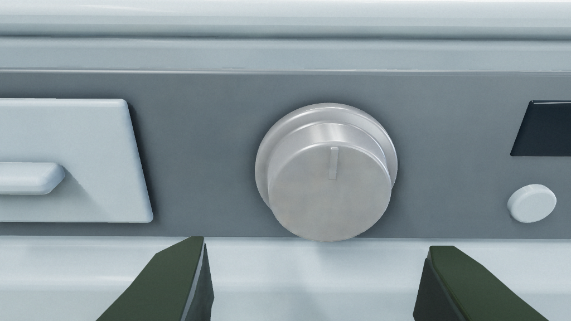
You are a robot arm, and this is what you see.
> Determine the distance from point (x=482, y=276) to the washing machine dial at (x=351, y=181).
43 mm
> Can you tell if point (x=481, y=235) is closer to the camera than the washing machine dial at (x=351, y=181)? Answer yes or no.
no
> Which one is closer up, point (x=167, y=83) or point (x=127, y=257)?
point (x=167, y=83)
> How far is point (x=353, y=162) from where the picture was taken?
103 mm
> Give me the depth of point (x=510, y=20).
101 mm
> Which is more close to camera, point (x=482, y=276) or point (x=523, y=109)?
point (x=482, y=276)
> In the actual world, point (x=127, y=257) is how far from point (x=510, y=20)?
159 mm
